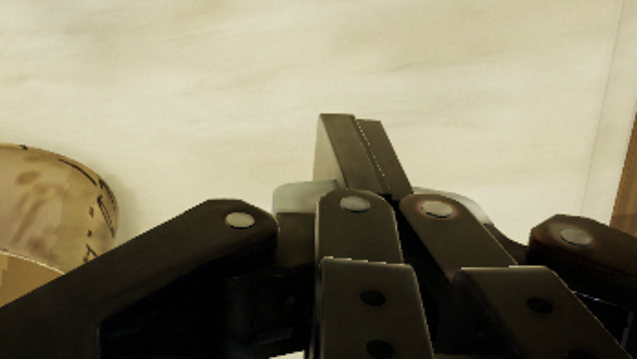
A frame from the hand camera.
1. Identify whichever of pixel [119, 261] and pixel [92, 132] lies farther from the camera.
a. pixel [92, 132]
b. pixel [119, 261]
a
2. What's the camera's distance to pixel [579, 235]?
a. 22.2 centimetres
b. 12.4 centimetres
b
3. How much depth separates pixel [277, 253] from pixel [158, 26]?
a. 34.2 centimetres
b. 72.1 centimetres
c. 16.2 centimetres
c
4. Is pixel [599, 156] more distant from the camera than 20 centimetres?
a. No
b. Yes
b
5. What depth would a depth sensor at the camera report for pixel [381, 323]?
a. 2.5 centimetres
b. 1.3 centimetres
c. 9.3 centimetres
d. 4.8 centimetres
c
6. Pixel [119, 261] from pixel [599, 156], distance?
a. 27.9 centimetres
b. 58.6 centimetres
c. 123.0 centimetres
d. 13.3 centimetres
a
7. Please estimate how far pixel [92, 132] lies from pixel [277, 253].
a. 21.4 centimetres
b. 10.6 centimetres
a
